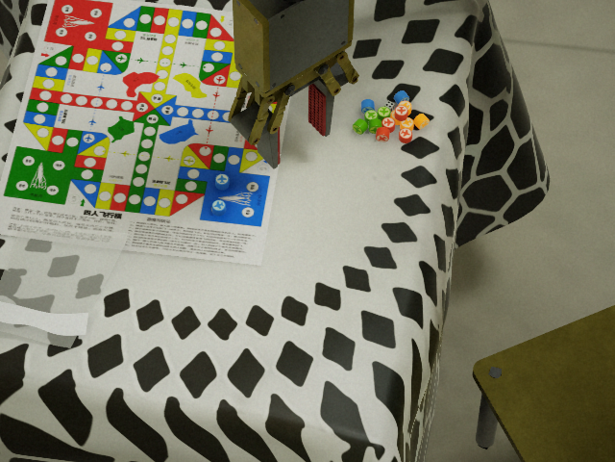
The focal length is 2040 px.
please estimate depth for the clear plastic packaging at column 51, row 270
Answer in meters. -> Around 1.73 m.
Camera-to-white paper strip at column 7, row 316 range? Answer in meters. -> Around 1.70 m.
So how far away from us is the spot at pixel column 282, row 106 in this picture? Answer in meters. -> Around 1.67 m.
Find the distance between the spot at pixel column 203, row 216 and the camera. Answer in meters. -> Around 1.77 m.
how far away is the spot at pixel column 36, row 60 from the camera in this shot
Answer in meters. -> Around 1.86 m.
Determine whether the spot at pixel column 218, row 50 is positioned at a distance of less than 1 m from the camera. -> No.
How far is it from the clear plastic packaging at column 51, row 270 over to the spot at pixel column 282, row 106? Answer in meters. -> Around 0.25 m.
